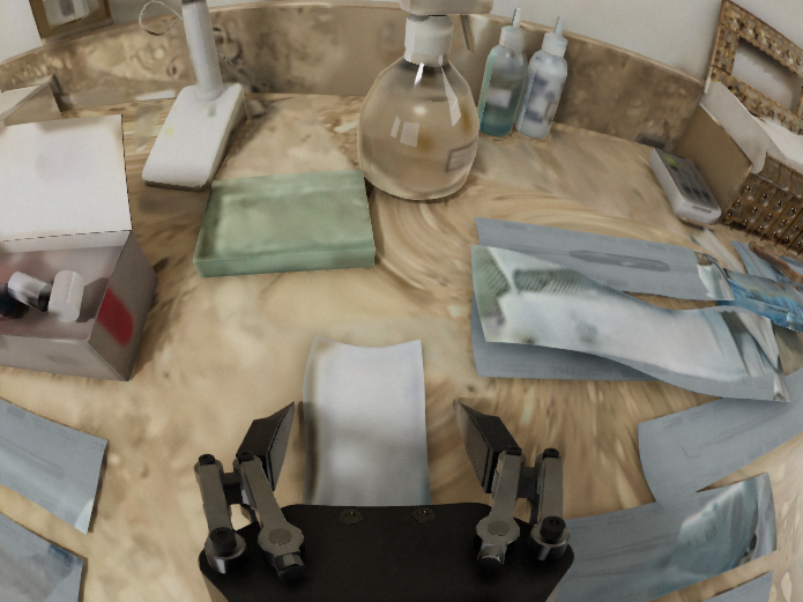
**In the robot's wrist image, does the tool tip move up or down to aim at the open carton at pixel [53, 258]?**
up

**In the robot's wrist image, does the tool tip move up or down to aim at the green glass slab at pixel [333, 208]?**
up

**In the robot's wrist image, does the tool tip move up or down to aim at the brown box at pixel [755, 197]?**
up

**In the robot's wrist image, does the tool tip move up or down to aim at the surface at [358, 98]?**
up

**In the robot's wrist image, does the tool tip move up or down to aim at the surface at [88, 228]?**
up

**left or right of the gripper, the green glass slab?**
left

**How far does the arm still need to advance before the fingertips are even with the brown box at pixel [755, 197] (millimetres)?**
79

